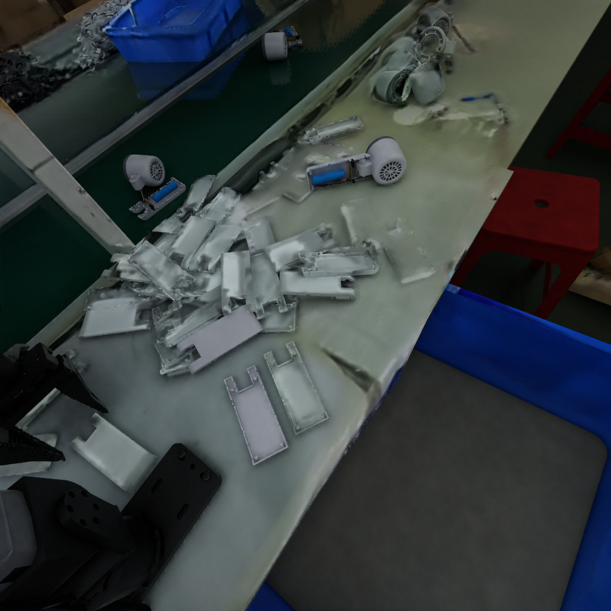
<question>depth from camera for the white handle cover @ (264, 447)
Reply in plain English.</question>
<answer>From the lens, the white handle cover @ (264, 447) is about 36.1 cm away.</answer>
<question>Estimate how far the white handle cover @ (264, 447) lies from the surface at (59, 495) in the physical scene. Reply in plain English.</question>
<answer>The distance of the surface at (59, 495) from the white handle cover @ (264, 447) is about 18.2 cm.</answer>
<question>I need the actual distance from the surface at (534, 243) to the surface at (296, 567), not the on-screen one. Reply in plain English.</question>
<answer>Measured in 3D, the distance from the surface at (534, 243) to the surface at (296, 567) is 87.3 cm.</answer>
